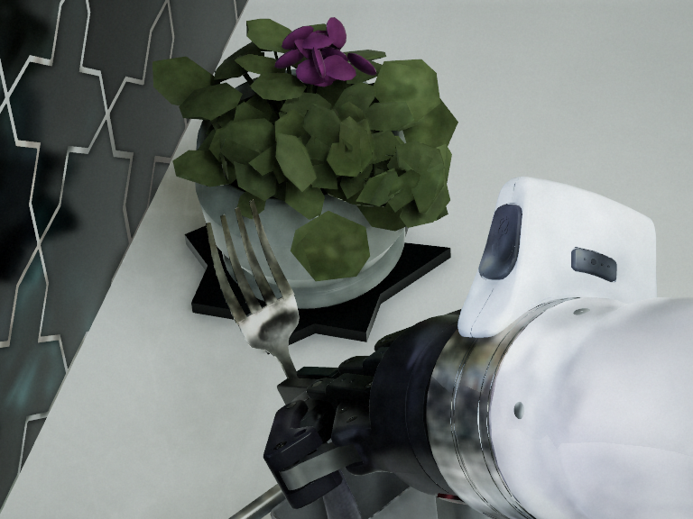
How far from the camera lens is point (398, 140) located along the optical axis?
47.21 inches

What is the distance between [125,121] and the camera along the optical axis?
130.3 cm

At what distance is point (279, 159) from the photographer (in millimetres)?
1158

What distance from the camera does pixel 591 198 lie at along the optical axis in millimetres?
851

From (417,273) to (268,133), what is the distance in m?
0.154

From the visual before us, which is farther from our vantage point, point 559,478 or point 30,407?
point 30,407

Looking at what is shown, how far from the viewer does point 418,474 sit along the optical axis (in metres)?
0.873

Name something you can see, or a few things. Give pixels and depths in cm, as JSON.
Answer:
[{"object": "metal fork", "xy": [272, 329], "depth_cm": 100.6}]

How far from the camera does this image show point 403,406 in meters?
0.864

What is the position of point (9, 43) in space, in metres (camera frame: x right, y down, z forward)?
(-0.169, -0.108, 1.116)

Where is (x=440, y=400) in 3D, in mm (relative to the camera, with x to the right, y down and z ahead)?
(35, 53, 828)

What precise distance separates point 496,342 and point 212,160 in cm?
43.6

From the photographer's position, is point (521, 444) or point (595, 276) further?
point (595, 276)

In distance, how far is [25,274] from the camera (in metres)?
1.187

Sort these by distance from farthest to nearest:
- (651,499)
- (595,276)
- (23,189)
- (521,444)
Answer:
(23,189) > (595,276) > (521,444) > (651,499)

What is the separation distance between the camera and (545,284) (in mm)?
826

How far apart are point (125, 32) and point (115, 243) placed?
12.8 centimetres

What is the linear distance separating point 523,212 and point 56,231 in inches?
17.65
